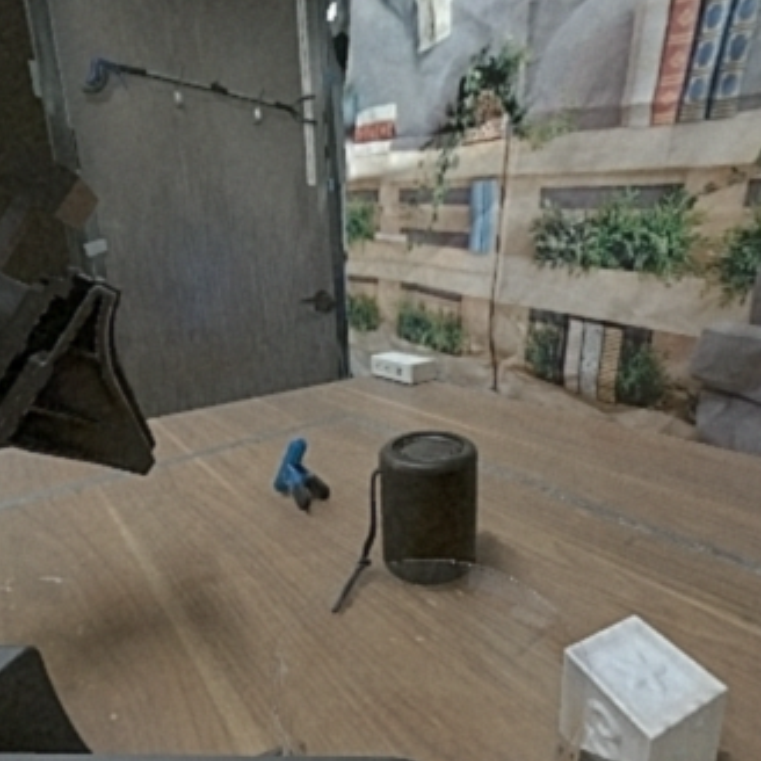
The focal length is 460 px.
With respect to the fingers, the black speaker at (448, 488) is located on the right.
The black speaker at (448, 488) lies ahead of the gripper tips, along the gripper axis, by 8.4 in.
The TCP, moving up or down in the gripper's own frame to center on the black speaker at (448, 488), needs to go 0.6 in down.
